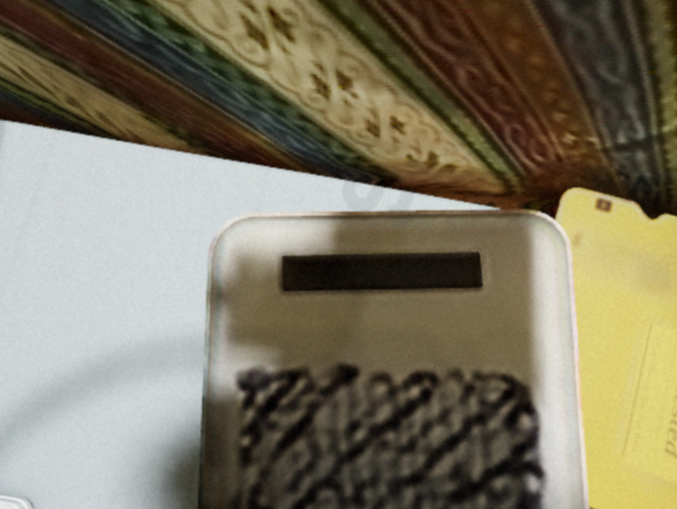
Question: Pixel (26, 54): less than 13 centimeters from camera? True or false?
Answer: false

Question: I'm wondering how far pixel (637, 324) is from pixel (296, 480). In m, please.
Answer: Somewhere around 0.140 meters.

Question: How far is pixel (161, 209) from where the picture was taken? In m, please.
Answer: Maybe 0.201 meters.

